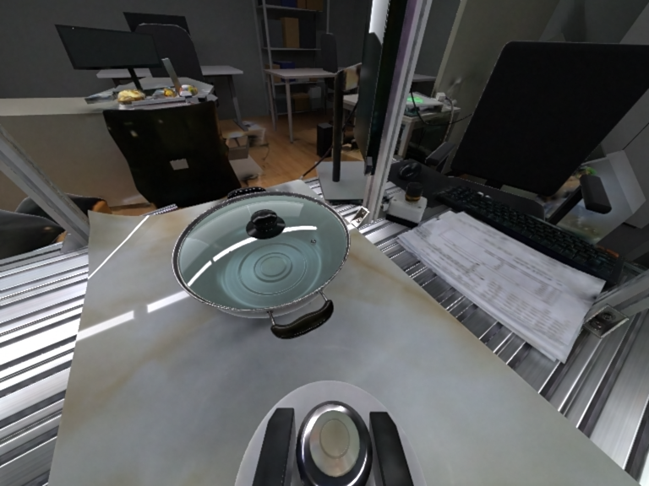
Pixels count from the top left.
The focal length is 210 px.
pointing at the clear glass lid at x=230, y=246: required horizontal and vertical move
Give it in millimeters.
Left: 140mm and up: 16mm
Lateral shift needed to align the end effector with the pot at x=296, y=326? Give it in millimeters.
Left: 36mm
find the forward offset of the pot from the fingertips along the gripper's axis
Give it in millimeters.
Roughly 147mm
